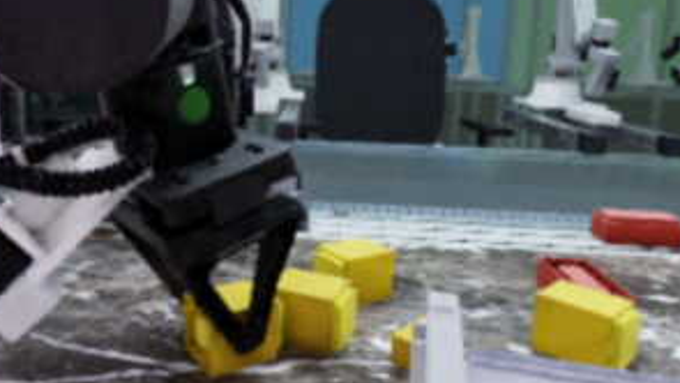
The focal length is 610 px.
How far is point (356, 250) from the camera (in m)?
0.389
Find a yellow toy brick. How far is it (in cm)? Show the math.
Position in the image: (333, 310)
Edge pixels: (306, 352), (322, 275)
Size in pixels = sqrt((322 - 306)^2 + (352 - 275)^2) = 79 px
Real size ≈ 4.2 cm
Depth = focal length * real size / size in pixels = 610 * 4.2 / 79 = 32.4 cm
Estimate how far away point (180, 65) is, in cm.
25.1
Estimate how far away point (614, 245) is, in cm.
51.6
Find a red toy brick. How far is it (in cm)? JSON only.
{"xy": [660, 227], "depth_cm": 51.2}
